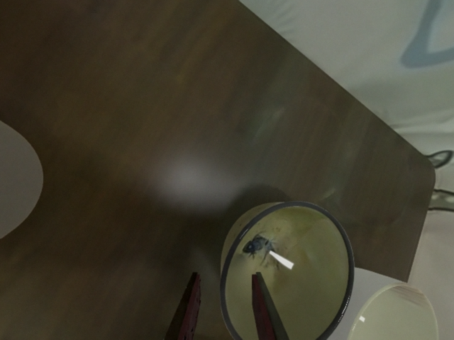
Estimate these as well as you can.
How far off is point 262,243 from the hand's fingertips?
=> 6.5 cm
How far off is point 336,319 from the hand's fingertips?
=> 9.6 cm
How far off is point 387,327 from the hand's fingertips?
=> 20.7 cm
